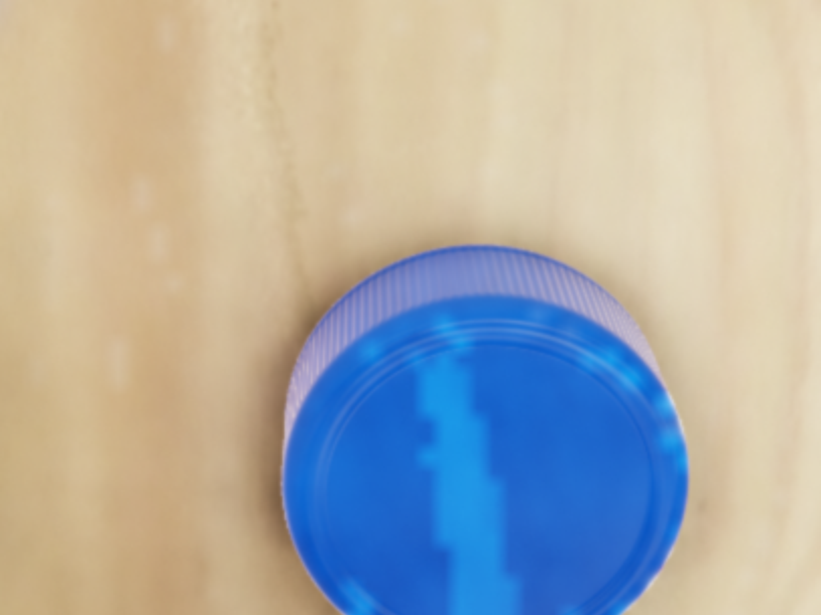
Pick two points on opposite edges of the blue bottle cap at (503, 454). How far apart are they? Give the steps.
Actual size ~ 2.9 cm
Endpoints: (282, 454), (687, 454)
Size in the image = 687 - 282 = 405 px
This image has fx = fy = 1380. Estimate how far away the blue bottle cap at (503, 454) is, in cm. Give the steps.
Distance = focal length * actual size / size in the image = 1380 * 2.9 / 405 = 9.9 cm
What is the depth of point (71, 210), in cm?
10.6
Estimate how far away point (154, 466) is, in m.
0.112
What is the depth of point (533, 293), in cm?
9.8
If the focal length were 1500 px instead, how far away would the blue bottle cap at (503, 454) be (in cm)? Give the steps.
Distance = focal length * actual size / size in the image = 1500 * 2.9 / 405 = 10.7 cm
